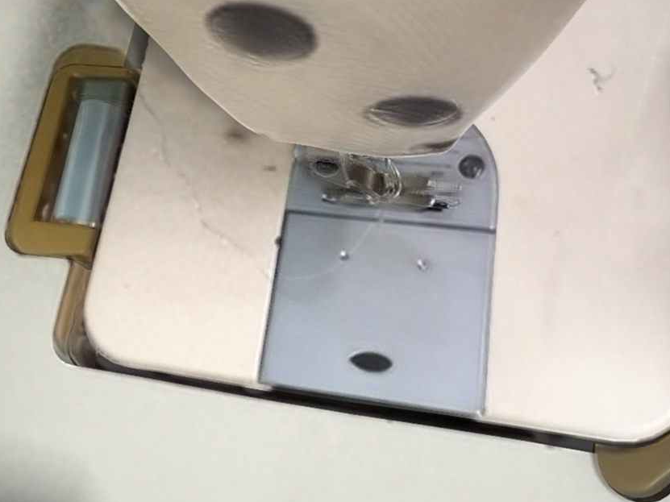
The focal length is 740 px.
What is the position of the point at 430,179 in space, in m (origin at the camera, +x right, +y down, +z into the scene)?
(0.028, -0.021, 0.221)

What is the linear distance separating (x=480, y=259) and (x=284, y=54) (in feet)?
0.40

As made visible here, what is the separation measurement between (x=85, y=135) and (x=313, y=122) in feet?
0.44

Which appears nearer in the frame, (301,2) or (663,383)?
(301,2)

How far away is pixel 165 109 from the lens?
0.803 ft

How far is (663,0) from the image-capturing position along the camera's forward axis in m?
0.24

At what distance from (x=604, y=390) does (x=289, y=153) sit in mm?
114

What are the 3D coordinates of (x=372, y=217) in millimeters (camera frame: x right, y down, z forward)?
(11, -10, 227)

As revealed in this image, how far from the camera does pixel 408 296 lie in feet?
0.72

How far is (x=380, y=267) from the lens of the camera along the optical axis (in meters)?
0.22

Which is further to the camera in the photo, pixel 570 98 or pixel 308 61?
pixel 570 98

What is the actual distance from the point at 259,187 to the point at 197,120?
3.3cm

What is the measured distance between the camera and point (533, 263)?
0.721ft

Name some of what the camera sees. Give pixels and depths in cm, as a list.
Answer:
- sewing machine slide plate [341, 294]: 22.1 cm

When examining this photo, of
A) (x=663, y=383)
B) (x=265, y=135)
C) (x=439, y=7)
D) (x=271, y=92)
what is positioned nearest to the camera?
(x=439, y=7)

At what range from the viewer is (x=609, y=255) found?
0.718 feet

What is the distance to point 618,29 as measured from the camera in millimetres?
240

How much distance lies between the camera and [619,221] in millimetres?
222
